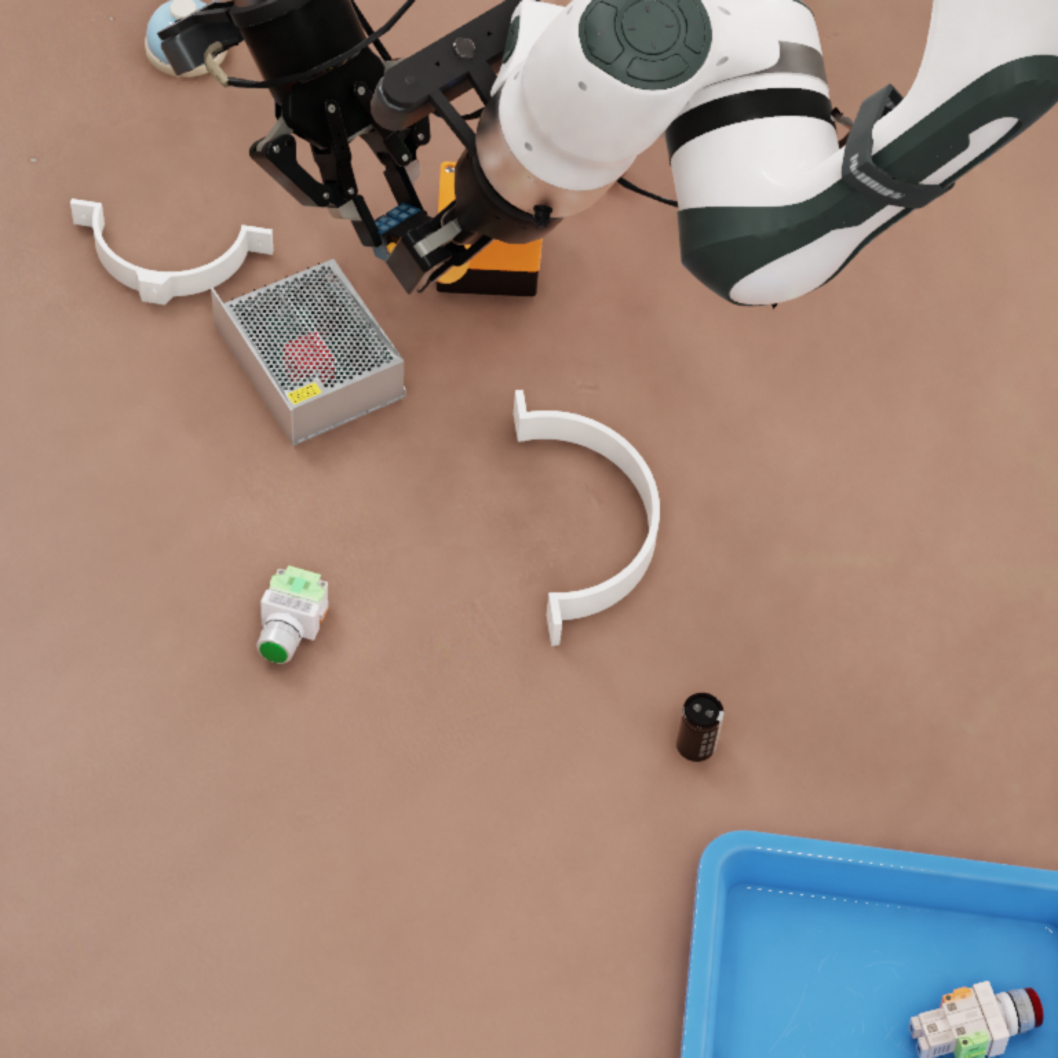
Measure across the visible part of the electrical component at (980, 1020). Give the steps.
Actual span ≈ 8.2 cm
Endpoints: (912, 1038), (1041, 1005)
Span in the image = √((1041 − 912)² + (1038 − 1005)²) = 133 px
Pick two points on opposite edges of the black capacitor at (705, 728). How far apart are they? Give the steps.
Actual span ≈ 2.7 cm
Endpoints: (679, 723), (720, 731)
Span in the image = √((720 − 679)² + (731 − 723)²) = 42 px
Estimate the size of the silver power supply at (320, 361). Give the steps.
Actual span ≈ 11.8 cm
Endpoints: (270, 283), (357, 418)
Span in the image = √((357 − 270)² + (418 − 283)²) = 161 px
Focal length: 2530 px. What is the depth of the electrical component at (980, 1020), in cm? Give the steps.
Depth = focal length × actual span / span in the image = 2530 × 8.2 / 133 = 156.0 cm
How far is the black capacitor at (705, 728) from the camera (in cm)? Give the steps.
Depth = focal length × actual span / span in the image = 2530 × 2.7 / 42 = 162.6 cm
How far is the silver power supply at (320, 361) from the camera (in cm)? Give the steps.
Depth = focal length × actual span / span in the image = 2530 × 11.8 / 161 = 185.4 cm
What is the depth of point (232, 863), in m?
1.622
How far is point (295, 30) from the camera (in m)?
1.638
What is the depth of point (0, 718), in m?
1.672
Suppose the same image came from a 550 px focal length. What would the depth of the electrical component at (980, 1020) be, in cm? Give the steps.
Depth = focal length × actual span / span in the image = 550 × 8.2 / 133 = 33.9 cm
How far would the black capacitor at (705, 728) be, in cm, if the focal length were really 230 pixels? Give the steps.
Depth = focal length × actual span / span in the image = 230 × 2.7 / 42 = 14.8 cm
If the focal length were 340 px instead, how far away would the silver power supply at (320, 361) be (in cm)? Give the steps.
Depth = focal length × actual span / span in the image = 340 × 11.8 / 161 = 24.9 cm
